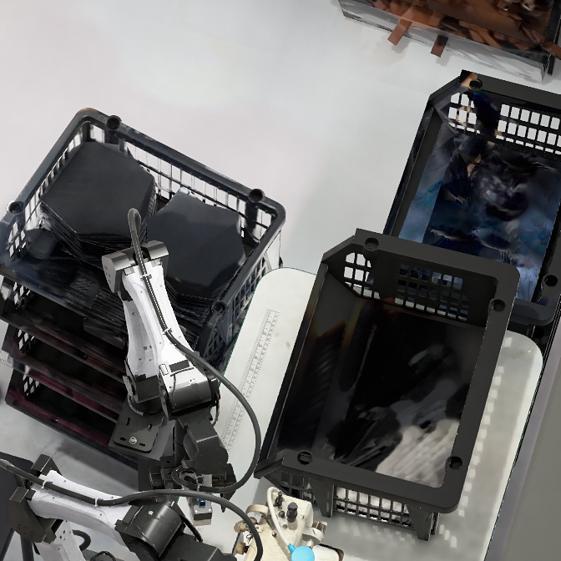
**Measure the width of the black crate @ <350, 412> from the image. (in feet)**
1.2

